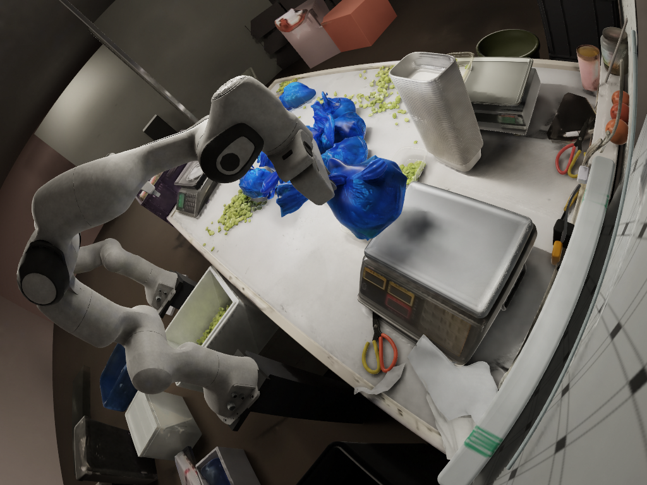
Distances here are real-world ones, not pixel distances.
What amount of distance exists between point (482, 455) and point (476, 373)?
25.4cm

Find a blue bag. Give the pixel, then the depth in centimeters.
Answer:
[358, 185], 63.7 centimeters

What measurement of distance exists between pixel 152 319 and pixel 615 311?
85.8cm

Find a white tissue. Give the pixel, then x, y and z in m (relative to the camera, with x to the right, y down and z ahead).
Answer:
(396, 371), at (0.163, 0.288, 0.674)

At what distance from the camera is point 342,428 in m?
1.410

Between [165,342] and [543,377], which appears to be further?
[165,342]

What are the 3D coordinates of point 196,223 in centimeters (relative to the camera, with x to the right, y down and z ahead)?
(-67.7, -10.2, 163.3)

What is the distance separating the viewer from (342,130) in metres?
1.117

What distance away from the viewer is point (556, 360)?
0.409m

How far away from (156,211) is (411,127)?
157.6 centimetres

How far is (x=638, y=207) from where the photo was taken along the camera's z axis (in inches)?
9.97

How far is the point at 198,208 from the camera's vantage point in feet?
5.295

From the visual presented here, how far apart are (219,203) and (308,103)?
2.296ft

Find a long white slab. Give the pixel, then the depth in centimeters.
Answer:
(557,300), 35.9 centimeters

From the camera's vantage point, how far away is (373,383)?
2.287 feet

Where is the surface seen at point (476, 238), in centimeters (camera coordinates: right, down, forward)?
(31.0, -0.8, 60.9)

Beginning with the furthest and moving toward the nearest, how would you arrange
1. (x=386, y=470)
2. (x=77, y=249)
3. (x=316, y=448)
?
1. (x=316, y=448)
2. (x=386, y=470)
3. (x=77, y=249)

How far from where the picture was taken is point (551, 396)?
0.269 meters

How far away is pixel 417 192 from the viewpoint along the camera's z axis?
2.475 ft

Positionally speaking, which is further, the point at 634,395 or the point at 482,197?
the point at 482,197
